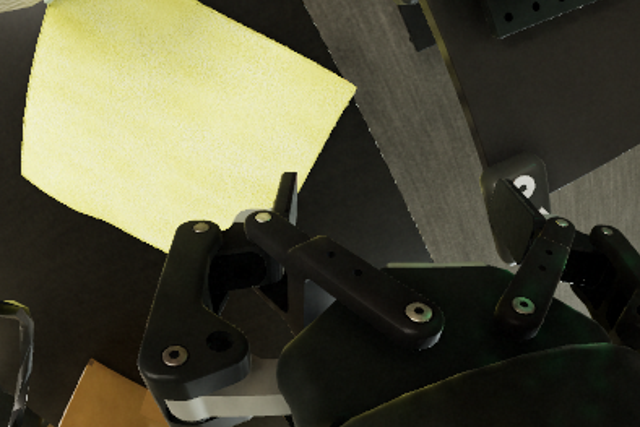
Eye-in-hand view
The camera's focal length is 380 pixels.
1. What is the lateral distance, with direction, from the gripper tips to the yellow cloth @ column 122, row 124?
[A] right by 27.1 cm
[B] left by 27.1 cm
B
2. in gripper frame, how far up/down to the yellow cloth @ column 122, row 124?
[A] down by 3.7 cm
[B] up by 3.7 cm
A
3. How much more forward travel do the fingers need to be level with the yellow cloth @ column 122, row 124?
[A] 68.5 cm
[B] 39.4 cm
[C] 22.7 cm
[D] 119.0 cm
C
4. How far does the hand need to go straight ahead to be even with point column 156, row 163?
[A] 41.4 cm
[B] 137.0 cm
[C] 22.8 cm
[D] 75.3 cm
C
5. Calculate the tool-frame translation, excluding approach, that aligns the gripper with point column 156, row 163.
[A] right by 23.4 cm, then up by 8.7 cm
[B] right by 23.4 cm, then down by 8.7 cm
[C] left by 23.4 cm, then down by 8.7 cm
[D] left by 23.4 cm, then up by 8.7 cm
C
